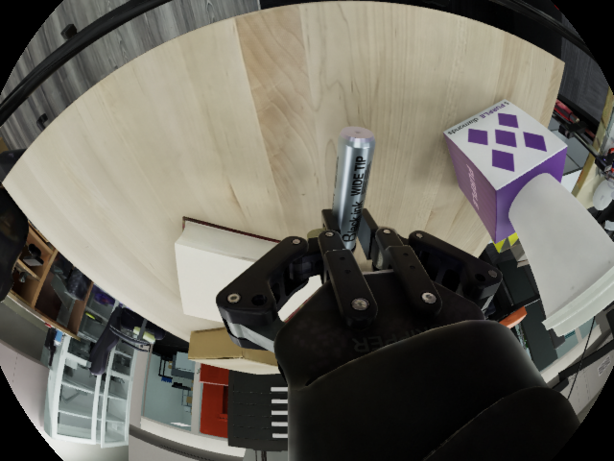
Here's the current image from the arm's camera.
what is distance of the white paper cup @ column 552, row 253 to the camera ~8.4 cm
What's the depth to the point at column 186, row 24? ~58.7 cm
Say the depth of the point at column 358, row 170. ~12.0 cm
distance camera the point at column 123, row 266 ~31.3 cm
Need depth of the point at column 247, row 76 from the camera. ~13.5 cm
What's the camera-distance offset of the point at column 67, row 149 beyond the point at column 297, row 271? ~2.2 cm
